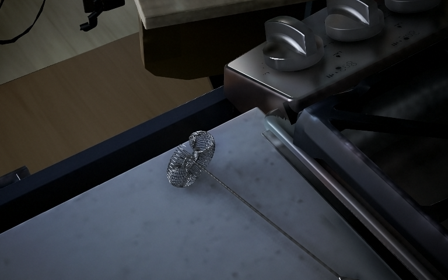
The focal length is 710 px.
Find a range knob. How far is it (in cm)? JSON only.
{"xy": [281, 32], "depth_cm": 59.3}
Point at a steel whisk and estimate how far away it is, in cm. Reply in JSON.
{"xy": [193, 163], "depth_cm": 52.4}
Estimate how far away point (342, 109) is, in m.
0.53
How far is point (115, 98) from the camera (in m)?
1.87
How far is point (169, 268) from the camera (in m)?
0.48
